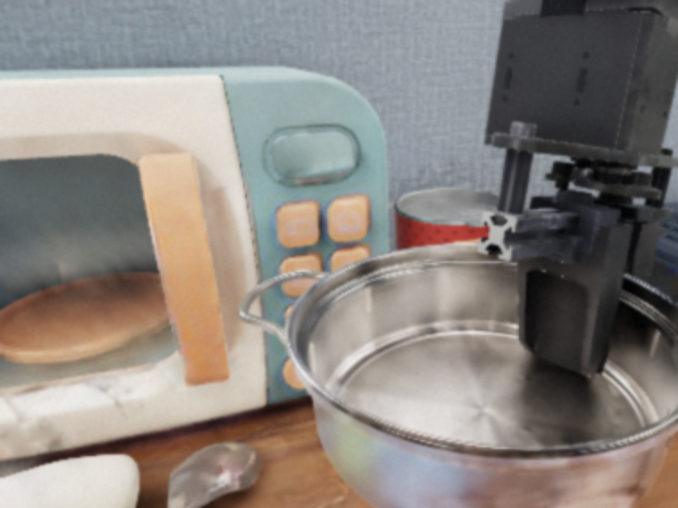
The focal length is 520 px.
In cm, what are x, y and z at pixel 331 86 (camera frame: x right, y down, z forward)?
(-0.2, -6.6, 21.3)

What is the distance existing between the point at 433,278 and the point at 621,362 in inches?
2.48

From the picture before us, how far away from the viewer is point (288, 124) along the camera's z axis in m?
0.215

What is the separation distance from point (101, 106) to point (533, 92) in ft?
0.486

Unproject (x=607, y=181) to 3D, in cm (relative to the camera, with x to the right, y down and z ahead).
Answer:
(7.4, -2.0, 13.6)

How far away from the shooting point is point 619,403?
13.4 centimetres

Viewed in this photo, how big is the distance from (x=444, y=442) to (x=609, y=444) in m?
0.027

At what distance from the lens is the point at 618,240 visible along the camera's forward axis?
12.9cm

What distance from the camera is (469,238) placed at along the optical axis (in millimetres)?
252

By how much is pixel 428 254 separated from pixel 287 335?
6.6 cm

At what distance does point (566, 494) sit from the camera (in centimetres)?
8.9

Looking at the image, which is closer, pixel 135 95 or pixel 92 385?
pixel 135 95

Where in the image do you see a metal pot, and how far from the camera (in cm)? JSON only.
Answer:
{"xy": [548, 451], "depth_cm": 8.1}

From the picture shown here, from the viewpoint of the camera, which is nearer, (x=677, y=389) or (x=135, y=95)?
(x=677, y=389)

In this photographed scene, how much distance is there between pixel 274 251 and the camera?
0.231 metres

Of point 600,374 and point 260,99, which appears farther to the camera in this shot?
point 260,99

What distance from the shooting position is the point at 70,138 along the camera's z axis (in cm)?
20.3

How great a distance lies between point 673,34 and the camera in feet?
0.417
